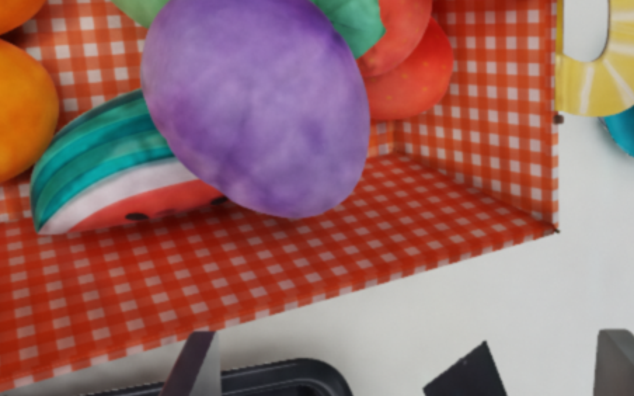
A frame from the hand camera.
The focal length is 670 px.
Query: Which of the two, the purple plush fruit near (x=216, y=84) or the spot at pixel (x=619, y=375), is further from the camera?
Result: purple plush fruit near (x=216, y=84)
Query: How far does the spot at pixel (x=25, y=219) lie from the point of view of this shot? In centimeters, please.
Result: 27.8
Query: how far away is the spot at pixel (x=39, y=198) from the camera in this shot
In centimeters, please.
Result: 25.6
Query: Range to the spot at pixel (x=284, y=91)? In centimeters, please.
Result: 19.8
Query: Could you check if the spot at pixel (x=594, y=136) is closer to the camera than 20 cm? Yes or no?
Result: No
